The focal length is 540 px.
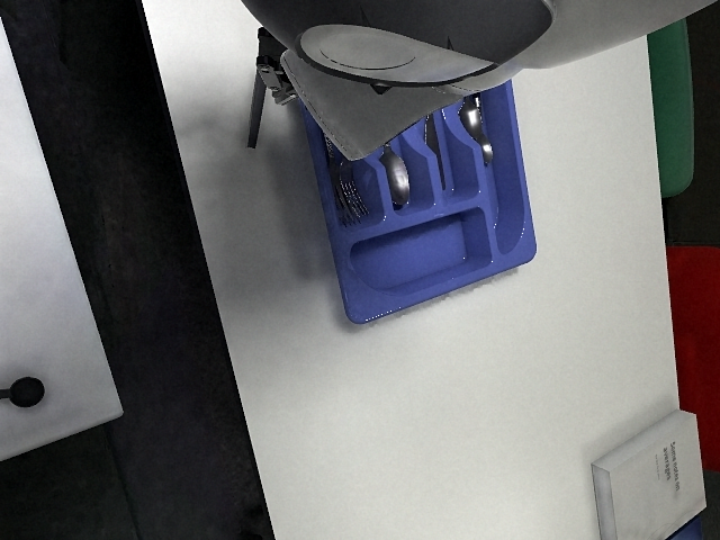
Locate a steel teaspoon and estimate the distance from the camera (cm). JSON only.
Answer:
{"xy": [468, 109], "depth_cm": 67.1}

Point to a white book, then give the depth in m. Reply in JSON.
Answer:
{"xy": [646, 496], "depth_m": 0.867}

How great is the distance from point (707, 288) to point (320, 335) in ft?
2.791

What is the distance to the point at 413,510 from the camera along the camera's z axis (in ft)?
2.224

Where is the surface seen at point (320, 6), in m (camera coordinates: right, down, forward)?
(-0.012, -0.077, 0.156)

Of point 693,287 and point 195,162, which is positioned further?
point 693,287

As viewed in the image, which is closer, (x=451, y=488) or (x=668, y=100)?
(x=451, y=488)

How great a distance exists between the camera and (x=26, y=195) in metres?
0.435

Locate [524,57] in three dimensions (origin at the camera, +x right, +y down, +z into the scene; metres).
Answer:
(0.068, -0.087, 0.221)

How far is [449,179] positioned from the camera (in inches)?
26.36

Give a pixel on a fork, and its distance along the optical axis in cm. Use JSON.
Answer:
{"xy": [344, 176], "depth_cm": 59.1}

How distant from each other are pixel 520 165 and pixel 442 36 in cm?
53.5

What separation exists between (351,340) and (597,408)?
18.35 inches

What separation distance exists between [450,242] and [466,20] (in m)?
0.521

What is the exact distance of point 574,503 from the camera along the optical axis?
0.831m

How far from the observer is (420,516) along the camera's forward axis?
2.244 feet

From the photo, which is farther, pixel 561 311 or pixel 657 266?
pixel 657 266

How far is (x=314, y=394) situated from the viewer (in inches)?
23.57

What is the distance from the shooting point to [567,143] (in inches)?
30.36

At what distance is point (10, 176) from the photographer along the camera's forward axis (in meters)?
0.429
